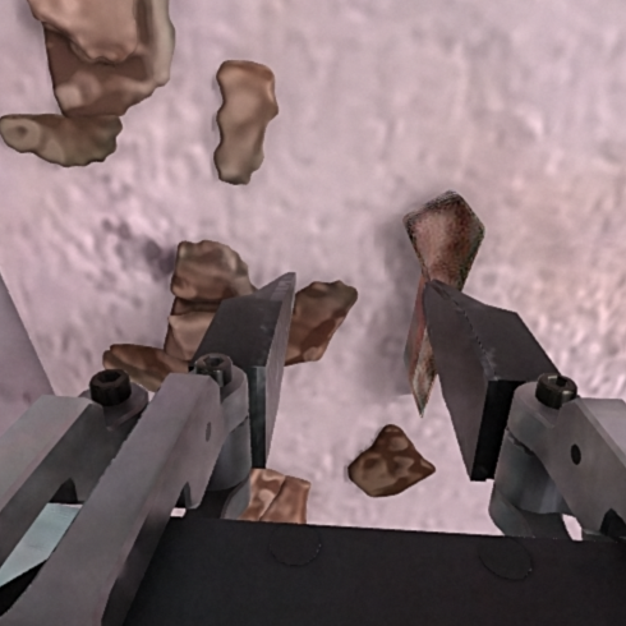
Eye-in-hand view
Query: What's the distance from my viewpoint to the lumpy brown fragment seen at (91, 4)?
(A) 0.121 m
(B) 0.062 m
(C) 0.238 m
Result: A
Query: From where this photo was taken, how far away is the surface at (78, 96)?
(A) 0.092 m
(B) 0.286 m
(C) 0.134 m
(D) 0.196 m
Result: C
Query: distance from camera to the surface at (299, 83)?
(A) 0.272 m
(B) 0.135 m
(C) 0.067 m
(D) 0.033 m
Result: B
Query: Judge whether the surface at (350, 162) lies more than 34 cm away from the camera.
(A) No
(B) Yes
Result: A
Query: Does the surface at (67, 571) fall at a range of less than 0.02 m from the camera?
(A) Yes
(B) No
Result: B
